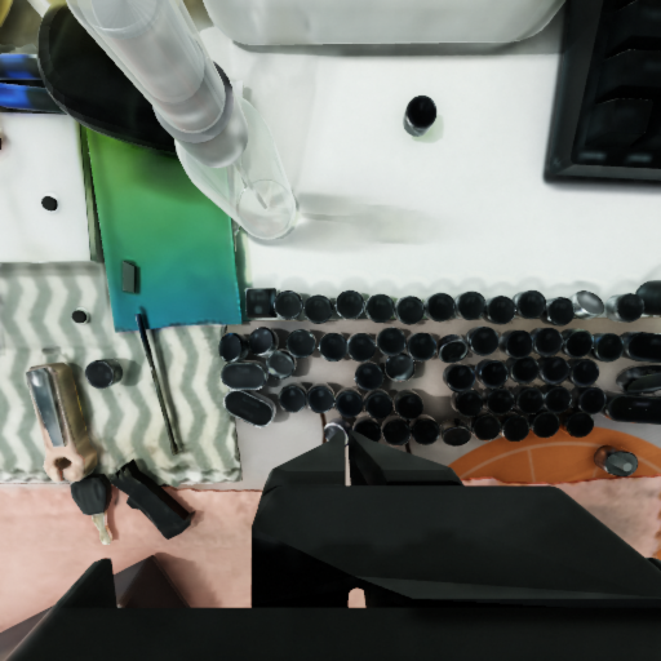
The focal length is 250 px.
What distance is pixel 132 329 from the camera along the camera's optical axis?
14.3cm

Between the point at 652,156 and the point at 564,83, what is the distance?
0.060 metres

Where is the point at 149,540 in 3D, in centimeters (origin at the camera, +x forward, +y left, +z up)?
(16.1, 11.8, -13.6)

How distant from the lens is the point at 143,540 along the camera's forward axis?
16.1 cm

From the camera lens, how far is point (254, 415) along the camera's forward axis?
0.144 meters

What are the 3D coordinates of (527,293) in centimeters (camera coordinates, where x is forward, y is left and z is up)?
(14.0, -11.1, 2.1)

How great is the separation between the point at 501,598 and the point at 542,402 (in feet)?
0.481

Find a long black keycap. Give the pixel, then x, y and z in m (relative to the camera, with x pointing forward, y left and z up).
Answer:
(624,411), at (0.145, -0.171, -0.047)

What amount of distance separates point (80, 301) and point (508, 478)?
0.929 feet

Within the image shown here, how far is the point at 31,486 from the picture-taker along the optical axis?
157 mm

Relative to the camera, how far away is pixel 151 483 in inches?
6.03

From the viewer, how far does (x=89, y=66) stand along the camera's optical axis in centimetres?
10.9

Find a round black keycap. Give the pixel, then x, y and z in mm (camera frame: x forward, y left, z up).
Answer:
(233, 346), at (137, 54, -9)

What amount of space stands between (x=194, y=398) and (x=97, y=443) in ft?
0.224

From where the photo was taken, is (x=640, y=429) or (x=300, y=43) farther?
(x=640, y=429)

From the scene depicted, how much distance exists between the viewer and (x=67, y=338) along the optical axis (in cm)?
14.7

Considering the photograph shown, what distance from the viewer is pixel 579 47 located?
0.417 ft
